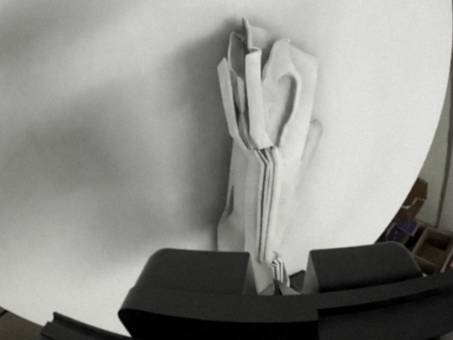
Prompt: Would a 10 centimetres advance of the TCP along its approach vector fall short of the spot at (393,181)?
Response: yes

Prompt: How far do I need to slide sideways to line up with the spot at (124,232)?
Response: left: 9.7 centimetres

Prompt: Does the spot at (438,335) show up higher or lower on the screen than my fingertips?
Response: lower

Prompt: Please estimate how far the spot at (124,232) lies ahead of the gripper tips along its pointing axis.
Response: approximately 1.2 centimetres

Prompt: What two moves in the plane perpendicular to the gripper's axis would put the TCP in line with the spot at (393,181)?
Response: right: 20.2 centimetres, then down: 6.1 centimetres

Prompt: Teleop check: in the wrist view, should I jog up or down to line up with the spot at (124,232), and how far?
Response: up: 2.6 centimetres

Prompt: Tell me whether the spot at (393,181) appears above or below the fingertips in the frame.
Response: above

